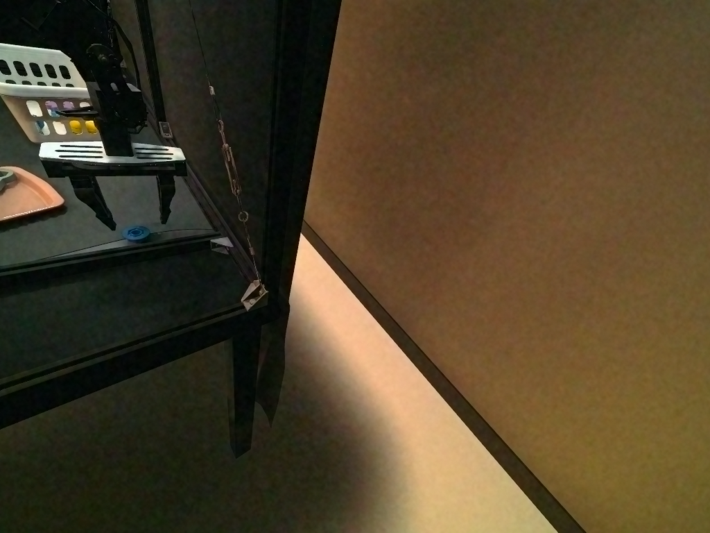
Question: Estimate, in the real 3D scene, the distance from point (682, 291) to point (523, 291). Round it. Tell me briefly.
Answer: Close to 33cm.

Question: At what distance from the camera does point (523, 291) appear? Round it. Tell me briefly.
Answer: That's 87cm.

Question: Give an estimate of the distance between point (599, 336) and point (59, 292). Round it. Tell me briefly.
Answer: 112cm or so.

